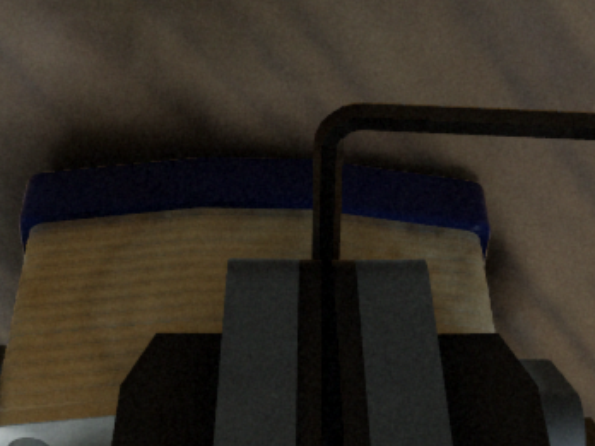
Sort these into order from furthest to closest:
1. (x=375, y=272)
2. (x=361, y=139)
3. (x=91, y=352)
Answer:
(x=361, y=139) > (x=91, y=352) > (x=375, y=272)

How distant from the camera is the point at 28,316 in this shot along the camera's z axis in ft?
0.424

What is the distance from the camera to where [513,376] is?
3.46 inches

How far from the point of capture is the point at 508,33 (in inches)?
5.33

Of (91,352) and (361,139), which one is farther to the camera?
(361,139)

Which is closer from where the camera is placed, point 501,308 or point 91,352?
point 91,352

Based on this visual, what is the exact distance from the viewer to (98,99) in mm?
141

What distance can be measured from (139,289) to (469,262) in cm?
3.5

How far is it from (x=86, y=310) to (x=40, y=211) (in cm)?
1.6

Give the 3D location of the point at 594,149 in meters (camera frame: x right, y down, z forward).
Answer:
(0.033, -0.008, 0.146)

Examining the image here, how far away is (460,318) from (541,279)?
3.1 cm

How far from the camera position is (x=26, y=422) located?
4.69 inches

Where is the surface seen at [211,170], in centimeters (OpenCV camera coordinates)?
(-0.9, -0.6, 14.2)

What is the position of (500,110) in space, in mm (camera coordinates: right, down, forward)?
(13, -7, 85)

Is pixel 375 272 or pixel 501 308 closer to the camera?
pixel 375 272

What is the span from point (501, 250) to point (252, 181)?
0.034 m

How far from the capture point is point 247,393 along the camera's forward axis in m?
0.081

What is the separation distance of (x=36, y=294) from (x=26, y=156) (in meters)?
0.021

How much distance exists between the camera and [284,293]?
8.8 centimetres

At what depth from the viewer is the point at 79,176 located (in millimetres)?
143

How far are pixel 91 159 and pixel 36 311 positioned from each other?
0.024m

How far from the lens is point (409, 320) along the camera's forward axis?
3.40 inches

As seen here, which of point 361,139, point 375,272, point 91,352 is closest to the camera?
point 375,272
